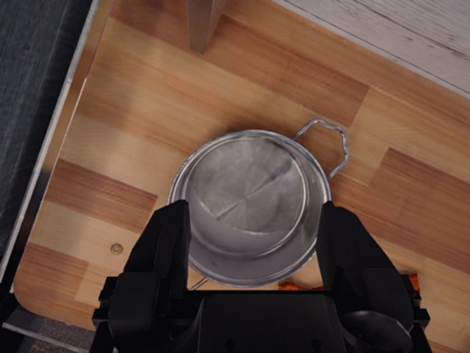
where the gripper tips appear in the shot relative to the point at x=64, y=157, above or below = below
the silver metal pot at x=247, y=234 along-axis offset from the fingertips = 78 mm
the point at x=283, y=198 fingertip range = 111 mm
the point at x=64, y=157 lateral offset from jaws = 113 mm left
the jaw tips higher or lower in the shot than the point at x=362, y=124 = lower
